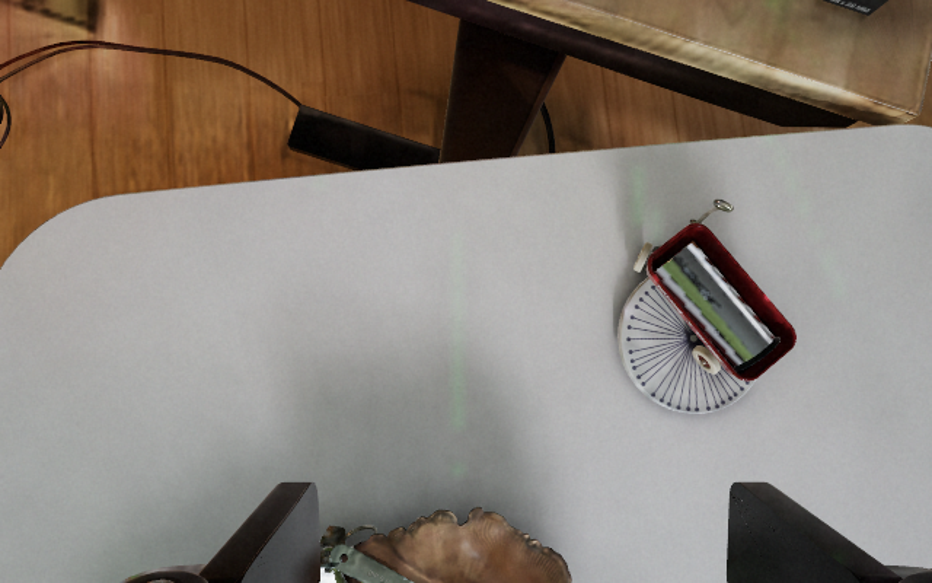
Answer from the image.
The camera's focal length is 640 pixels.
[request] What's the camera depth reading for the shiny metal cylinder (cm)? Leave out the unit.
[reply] 38.8
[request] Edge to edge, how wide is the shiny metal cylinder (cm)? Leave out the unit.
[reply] 3.0
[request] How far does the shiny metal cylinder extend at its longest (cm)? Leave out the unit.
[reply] 8.0
